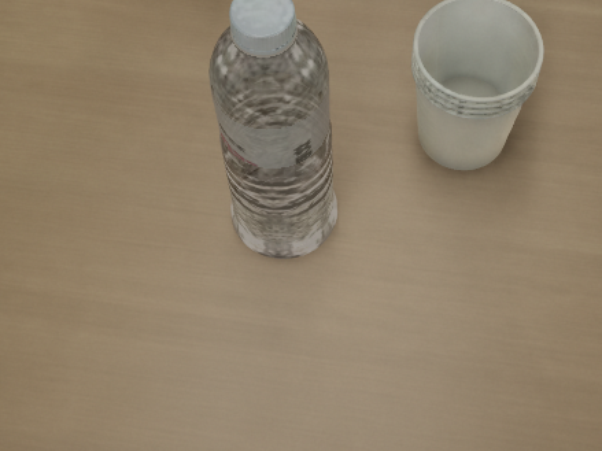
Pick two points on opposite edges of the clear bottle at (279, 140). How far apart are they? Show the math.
Physical span ≈ 6.0 cm
Edge pixels: (221, 146), (331, 135)
Span in the image = √((331 - 221)² + (146 - 135)²) = 111 px
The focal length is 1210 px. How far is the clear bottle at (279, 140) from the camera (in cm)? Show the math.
Depth = focal length × physical span / span in the image = 1210 × 6.0 / 111 = 65.4 cm
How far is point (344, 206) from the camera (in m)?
0.750
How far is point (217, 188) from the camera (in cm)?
75.8
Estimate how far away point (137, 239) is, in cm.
74.1
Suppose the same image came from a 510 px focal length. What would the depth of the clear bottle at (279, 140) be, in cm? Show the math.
Depth = focal length × physical span / span in the image = 510 × 6.0 / 111 = 27.6 cm
